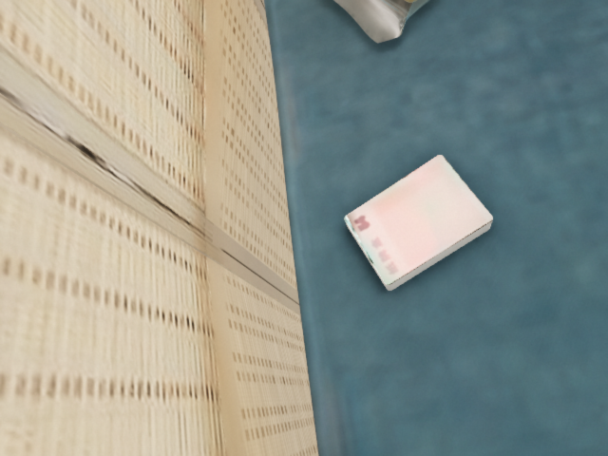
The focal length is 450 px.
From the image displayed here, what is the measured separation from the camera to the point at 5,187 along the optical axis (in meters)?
0.286

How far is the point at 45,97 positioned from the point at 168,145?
181mm

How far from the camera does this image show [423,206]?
28.1cm

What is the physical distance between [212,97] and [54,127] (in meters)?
0.320

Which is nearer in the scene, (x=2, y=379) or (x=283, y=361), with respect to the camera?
(x=2, y=379)

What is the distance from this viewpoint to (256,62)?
83.9cm

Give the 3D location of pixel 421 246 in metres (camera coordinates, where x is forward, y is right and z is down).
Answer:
(0.273, 0.070, 0.011)

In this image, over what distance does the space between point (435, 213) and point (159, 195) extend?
31.7 cm

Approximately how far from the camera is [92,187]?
38.0 centimetres

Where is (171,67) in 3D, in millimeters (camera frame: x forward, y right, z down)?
(540, -157, -190)

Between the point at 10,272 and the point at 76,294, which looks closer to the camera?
the point at 10,272

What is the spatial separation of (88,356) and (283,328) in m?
0.533

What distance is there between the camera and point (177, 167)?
1.756ft

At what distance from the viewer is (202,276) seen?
1.779 feet

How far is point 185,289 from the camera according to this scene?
0.486 m

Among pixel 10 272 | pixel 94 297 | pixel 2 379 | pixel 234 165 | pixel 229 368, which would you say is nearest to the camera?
pixel 2 379

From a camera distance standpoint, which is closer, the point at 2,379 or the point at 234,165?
the point at 2,379

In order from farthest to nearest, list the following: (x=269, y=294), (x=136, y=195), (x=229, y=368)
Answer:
(x=269, y=294), (x=229, y=368), (x=136, y=195)

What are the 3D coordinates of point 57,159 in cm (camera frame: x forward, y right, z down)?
(34.3, -18.6, -5.2)

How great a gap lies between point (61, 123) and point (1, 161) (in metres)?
0.079

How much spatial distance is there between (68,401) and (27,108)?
8.09 inches

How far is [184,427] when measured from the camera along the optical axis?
391 millimetres

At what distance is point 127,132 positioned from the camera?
1.465 feet
